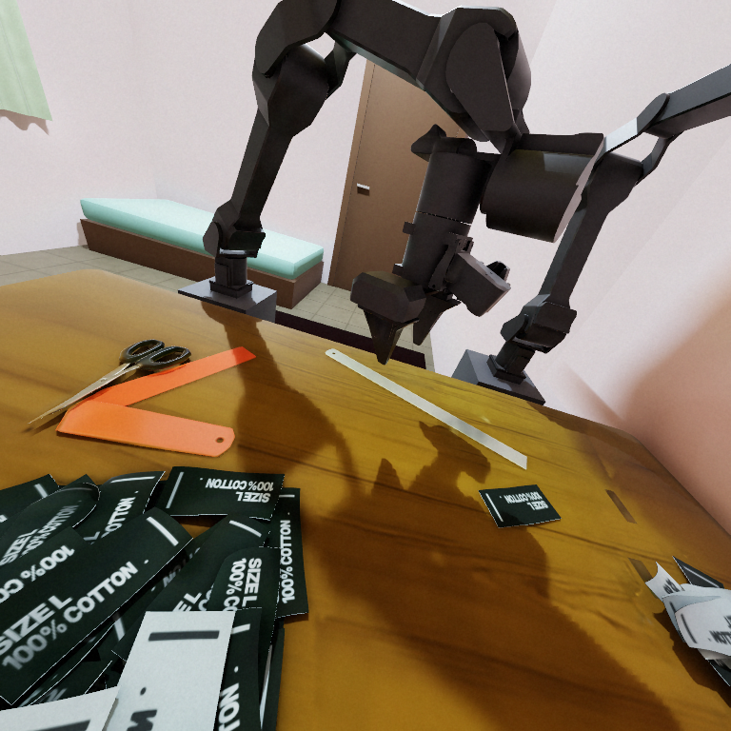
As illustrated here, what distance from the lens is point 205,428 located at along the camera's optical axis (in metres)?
0.275

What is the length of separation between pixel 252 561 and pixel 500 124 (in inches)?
13.62

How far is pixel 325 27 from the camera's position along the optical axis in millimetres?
259

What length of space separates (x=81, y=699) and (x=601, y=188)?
0.722 meters

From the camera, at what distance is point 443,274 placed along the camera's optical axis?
9.86 inches

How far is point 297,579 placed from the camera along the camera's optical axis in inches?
7.53

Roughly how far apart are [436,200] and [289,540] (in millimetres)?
315

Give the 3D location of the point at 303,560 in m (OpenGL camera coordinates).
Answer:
(-0.048, -0.150, -0.202)

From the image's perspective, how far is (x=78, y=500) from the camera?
0.609ft

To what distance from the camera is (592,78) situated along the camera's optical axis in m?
1.041

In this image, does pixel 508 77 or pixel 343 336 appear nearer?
pixel 508 77

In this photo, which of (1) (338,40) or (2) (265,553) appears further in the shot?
(1) (338,40)

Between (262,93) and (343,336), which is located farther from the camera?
(343,336)

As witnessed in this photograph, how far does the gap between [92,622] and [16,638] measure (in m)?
0.027

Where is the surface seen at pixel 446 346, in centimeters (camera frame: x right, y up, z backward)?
(59.3, 13.5, -190.5)

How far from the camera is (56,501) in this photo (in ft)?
0.600

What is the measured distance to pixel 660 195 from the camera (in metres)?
0.598
